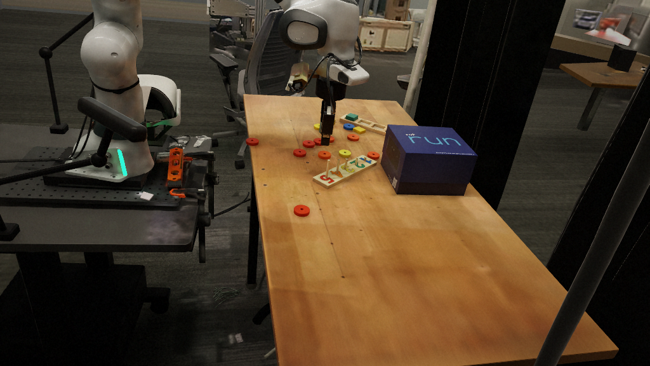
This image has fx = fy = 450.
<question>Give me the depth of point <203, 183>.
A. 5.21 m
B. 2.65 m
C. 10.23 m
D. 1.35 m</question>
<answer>D</answer>
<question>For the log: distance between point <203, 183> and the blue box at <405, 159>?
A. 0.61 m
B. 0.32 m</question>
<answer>A</answer>
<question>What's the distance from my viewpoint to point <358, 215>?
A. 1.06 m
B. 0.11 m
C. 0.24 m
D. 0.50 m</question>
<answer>A</answer>
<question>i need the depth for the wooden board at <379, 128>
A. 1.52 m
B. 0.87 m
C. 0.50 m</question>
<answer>A</answer>
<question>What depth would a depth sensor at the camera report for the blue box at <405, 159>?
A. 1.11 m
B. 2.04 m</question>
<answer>A</answer>
